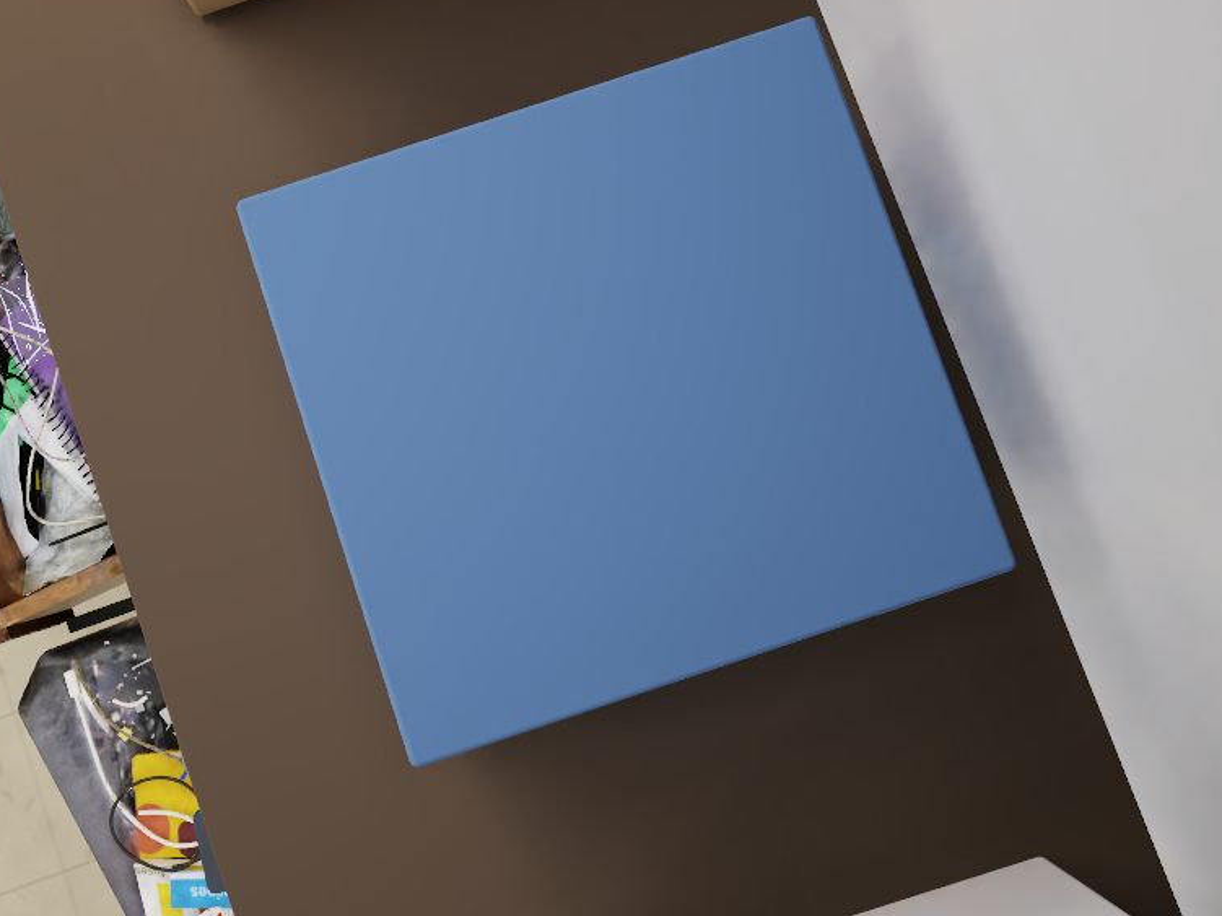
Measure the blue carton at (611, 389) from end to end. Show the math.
Physical size ≈ 17.8 cm
Opposite edges: (323, 485), (914, 289)
Size in the image = √((914 - 323)² + (485 - 289)²) = 623 px
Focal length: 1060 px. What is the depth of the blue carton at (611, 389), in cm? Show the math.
Depth = focal length · physical size / size in the image = 1060 · 17.8 / 623 = 30.3 cm
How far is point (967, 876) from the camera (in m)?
0.37
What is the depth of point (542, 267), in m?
0.31
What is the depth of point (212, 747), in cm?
37.4
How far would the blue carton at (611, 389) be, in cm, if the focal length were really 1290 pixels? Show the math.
Depth = focal length · physical size / size in the image = 1290 · 17.8 / 623 = 36.9 cm
